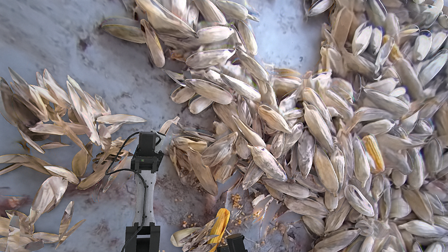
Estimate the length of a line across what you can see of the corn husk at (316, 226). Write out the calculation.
Real size: about 11.6 cm
Endpoints: (304, 215), (324, 234)
Size in the image = sqrt((324 - 304)^2 + (234 - 215)^2) = 28 px
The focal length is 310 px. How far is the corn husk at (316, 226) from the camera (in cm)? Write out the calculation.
Depth = focal length * real size / size in the image = 310 * 11.6 / 28 = 128.4 cm
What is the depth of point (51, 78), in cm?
122.9
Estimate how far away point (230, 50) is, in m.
1.410
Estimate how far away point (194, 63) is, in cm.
135.1
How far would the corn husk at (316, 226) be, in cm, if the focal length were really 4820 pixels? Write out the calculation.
Depth = focal length * real size / size in the image = 4820 * 11.6 / 28 = 1996.9 cm
